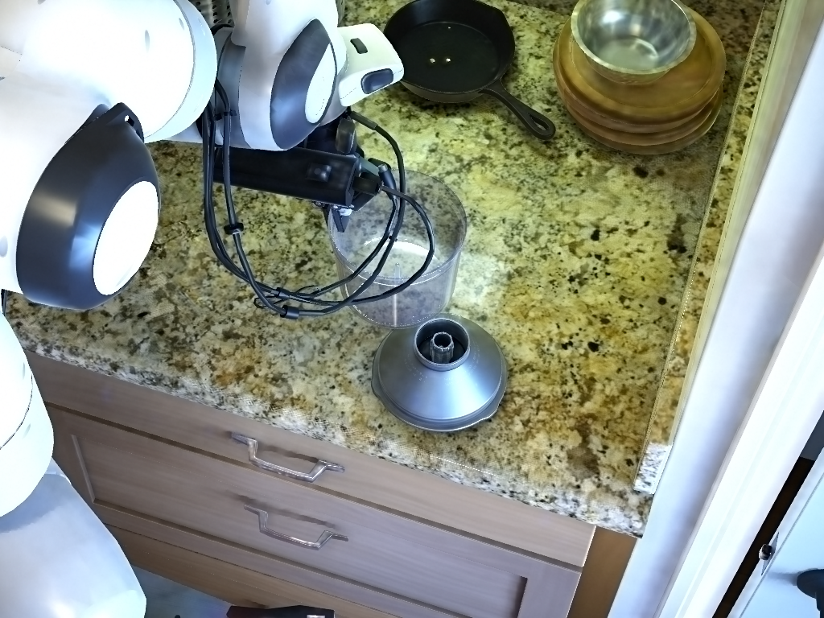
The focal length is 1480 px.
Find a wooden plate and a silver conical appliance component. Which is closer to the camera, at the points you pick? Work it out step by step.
Wooden plate: at (662, 136), depth ≈ 167.4 cm
Silver conical appliance component: at (439, 385), depth ≈ 145.7 cm
Depths: 145.7 < 167.4
Closer: silver conical appliance component
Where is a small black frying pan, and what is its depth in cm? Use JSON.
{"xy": [484, 43], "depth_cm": 178.8}
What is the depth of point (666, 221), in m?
1.656
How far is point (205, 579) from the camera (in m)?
2.039
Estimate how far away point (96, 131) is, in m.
0.806
